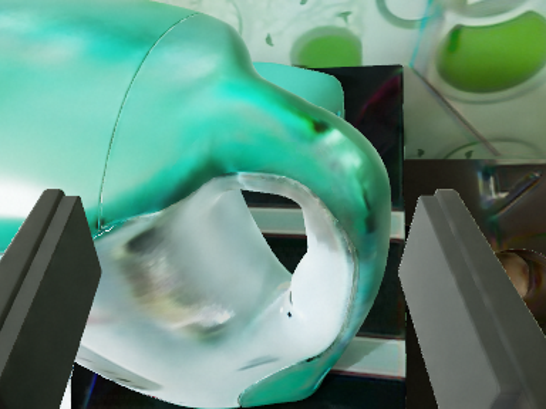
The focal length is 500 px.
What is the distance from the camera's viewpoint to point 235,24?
0.436m

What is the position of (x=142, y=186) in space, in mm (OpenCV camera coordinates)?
(-32, -4, 121)

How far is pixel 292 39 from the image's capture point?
441mm

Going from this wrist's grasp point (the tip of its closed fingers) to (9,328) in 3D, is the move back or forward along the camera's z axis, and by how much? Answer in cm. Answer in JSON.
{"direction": "back", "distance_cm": 3.2}

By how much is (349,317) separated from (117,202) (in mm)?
125

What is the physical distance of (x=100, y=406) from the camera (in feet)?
1.043

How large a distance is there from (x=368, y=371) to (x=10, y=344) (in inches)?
10.52

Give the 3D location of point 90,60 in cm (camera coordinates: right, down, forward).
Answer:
(-4.9, -3.8, 13.1)

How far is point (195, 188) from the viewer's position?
129mm

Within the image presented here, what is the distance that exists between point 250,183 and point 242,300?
103 millimetres

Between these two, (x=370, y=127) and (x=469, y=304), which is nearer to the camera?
(x=469, y=304)

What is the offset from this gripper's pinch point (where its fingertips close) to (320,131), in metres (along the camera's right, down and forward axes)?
(0.017, -0.026, 0.030)

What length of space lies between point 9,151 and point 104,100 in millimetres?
28

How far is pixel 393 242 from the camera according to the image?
1.145 feet

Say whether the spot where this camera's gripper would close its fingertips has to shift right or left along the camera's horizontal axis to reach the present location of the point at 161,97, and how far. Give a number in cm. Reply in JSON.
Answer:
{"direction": "left", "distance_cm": 2.4}

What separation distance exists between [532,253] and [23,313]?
1.353 ft

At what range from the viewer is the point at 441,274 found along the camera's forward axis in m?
0.085

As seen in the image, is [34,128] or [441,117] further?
[441,117]

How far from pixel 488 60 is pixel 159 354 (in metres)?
0.372

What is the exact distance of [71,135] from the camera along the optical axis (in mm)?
124

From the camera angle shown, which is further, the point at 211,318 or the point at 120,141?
the point at 211,318

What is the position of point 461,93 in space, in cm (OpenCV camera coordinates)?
(17.4, -10.3, 46.9)

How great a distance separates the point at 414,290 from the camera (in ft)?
0.327

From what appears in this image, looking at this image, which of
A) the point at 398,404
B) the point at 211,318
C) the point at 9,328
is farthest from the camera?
the point at 398,404

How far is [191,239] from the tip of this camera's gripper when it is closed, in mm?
63

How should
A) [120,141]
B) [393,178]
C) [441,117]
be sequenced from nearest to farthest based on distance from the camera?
[120,141] < [393,178] < [441,117]

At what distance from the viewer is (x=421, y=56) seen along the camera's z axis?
0.439 m
